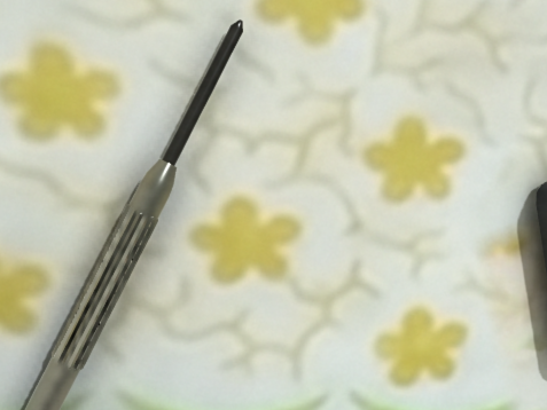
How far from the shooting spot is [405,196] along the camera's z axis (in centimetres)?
15.4

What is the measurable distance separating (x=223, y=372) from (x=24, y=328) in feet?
0.119

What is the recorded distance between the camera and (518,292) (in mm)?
166

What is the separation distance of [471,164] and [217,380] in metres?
0.064

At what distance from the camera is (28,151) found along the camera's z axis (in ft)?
0.430

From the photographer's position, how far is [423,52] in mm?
149

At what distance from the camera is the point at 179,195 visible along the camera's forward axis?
0.140 m

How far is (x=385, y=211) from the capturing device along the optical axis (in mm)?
153

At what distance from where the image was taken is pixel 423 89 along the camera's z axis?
0.151m

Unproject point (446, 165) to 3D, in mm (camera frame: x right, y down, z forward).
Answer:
(33, -8, 155)

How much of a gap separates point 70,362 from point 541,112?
3.96 inches

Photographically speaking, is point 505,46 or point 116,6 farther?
point 505,46

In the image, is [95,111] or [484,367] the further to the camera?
[484,367]

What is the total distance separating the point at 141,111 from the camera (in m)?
0.135

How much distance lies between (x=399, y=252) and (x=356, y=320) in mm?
15

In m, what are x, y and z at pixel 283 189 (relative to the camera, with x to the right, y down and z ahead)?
(0.002, -0.003, 0.146)

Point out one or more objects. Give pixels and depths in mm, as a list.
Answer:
- small silver screwdriver (141,218): 133 mm
